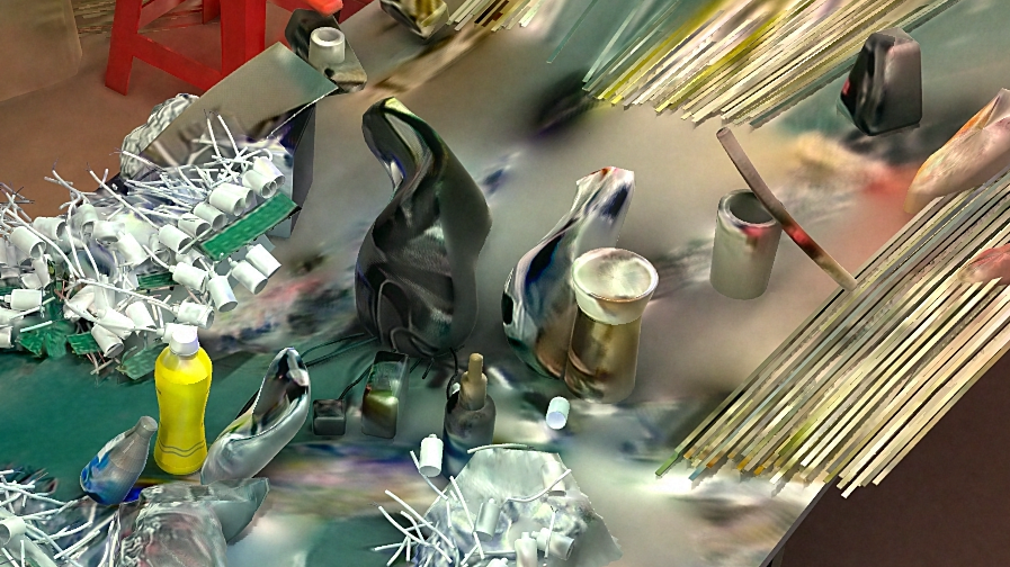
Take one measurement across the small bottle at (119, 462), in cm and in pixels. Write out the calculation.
Real size ≈ 5.5 cm
Opposite edges: (100, 451), (139, 475)
Apparent size = sqrt((139 - 100)^2 + (475 - 451)^2) = 46 px
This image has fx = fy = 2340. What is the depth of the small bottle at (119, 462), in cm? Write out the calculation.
Distance from the camera = focal length * real size / apparent size = 2340 * 5.5 / 46 = 279.8 cm
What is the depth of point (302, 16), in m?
3.607
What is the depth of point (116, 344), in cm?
299.7
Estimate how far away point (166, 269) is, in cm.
307.4
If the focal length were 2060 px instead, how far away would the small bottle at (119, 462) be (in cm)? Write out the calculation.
Distance from the camera = focal length * real size / apparent size = 2060 * 5.5 / 46 = 246.3 cm
